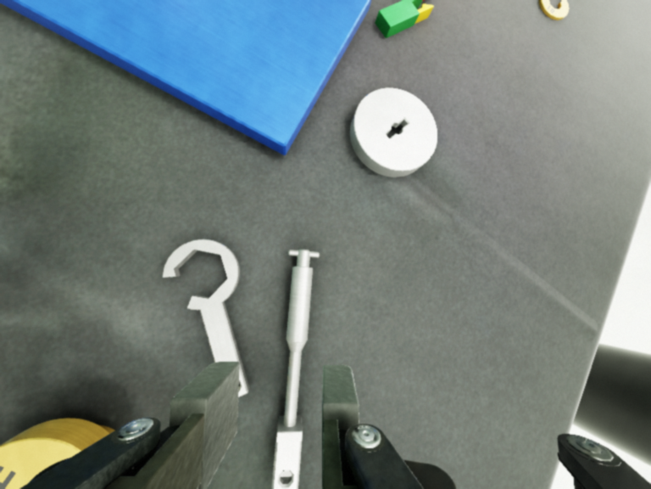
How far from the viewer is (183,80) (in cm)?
11.8

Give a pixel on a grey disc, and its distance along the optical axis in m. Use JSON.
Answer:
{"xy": [408, 146], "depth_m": 0.138}

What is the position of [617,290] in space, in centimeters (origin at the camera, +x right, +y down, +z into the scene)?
(146.7, 23.2, 111.5)

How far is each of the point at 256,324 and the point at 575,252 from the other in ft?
0.746

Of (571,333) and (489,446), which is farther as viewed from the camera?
(571,333)

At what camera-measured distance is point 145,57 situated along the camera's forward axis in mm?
116

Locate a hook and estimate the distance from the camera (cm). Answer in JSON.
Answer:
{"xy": [214, 332], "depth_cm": 11.1}

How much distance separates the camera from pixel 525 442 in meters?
0.136

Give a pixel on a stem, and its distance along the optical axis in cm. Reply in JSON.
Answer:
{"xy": [281, 459], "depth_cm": 10.1}

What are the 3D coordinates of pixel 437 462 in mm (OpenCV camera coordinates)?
(64, 124, 126)

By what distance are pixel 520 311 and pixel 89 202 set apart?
262 millimetres

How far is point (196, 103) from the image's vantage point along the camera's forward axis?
122mm

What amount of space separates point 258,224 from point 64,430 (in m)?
0.115

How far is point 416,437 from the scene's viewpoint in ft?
0.413

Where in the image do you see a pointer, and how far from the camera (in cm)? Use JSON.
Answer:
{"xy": [390, 21], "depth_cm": 15.2}

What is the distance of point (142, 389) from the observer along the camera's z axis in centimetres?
10.8

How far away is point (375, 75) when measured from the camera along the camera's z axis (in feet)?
0.506

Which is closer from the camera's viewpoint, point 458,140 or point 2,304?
point 2,304

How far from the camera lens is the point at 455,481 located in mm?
126

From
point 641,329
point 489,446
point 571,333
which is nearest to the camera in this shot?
point 489,446

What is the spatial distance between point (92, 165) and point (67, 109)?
3.5 cm
